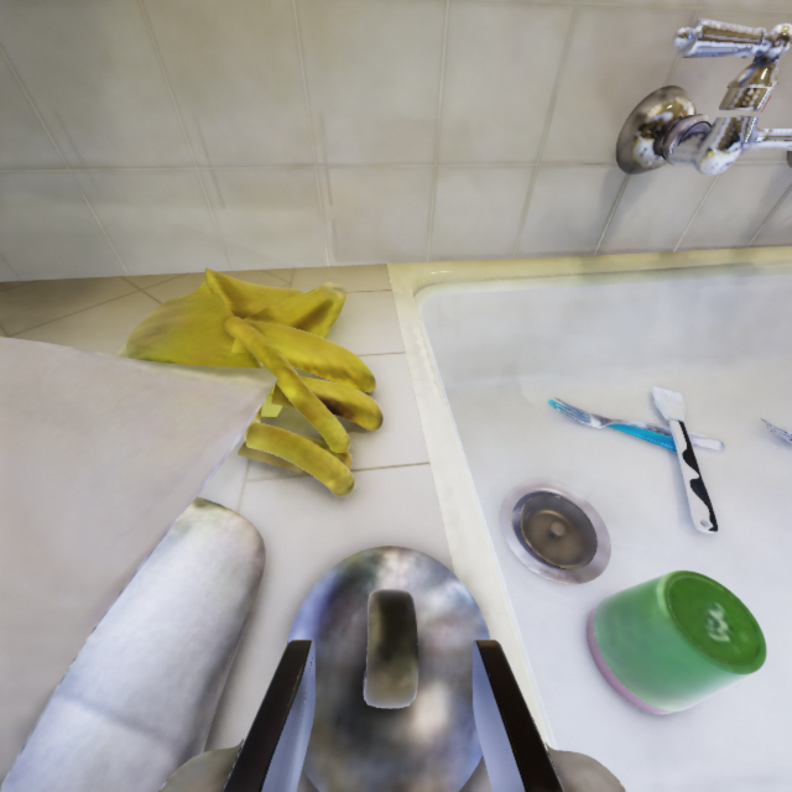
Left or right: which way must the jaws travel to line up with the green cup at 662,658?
right
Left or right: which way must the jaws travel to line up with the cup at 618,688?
right
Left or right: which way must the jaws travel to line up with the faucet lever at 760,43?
right
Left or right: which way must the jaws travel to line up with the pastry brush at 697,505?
right
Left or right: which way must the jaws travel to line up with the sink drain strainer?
right
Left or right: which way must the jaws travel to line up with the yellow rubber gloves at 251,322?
left
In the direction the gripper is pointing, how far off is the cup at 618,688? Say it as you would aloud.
one hundred sixty-seven millimetres
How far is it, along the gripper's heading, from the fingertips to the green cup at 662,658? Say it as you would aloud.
one hundred twenty-seven millimetres
